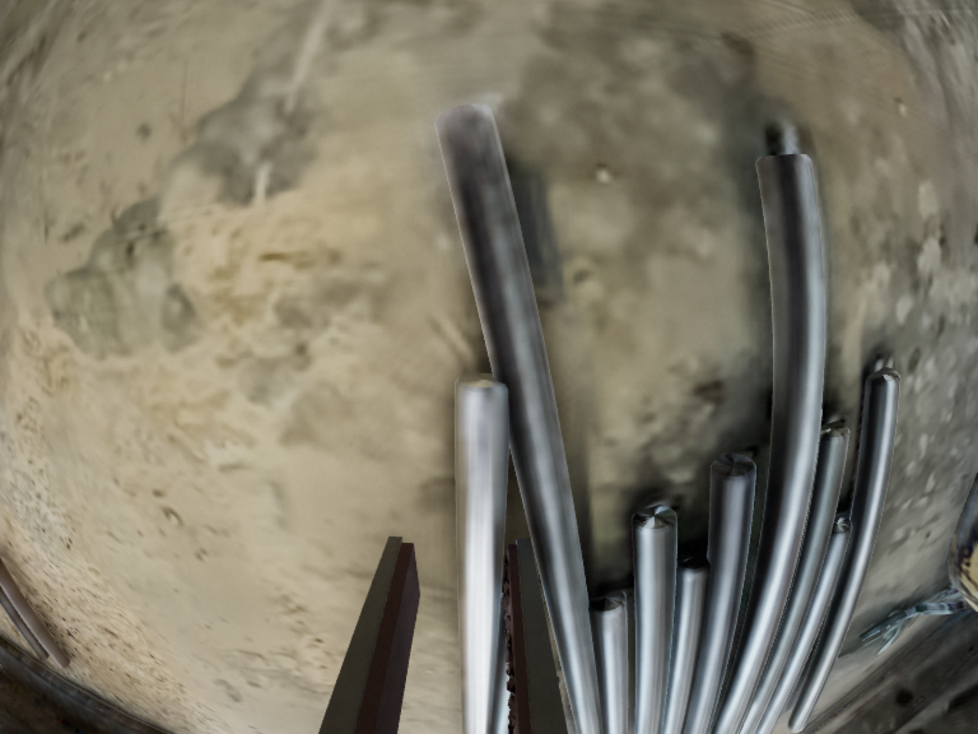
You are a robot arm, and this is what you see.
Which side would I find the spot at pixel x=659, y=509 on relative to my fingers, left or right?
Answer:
The spot at pixel x=659, y=509? right.
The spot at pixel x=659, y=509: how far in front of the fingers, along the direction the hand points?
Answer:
Something like 0.7 centimetres.
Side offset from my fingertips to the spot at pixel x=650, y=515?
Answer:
It's 4.9 centimetres to the right.
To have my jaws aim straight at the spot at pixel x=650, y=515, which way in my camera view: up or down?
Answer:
Shift up, then it points at the spot at pixel x=650, y=515.
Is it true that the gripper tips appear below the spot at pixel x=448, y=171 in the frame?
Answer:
Yes.
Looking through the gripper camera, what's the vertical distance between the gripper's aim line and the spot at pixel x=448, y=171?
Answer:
Target offset 9.3 centimetres up.
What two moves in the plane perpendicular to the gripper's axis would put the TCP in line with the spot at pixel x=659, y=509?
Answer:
To line the gripper up with the spot at pixel x=659, y=509 in its own frame, it should move 5.3 centimetres to the right and 1.2 centimetres up.
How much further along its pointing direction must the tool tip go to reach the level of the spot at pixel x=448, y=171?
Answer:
Roughly 0.5 centimetres.
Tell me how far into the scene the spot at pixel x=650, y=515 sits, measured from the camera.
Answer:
Somewhere near 10.7 centimetres.
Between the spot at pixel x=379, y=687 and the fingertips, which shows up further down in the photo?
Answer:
The spot at pixel x=379, y=687 is further down in the photo.
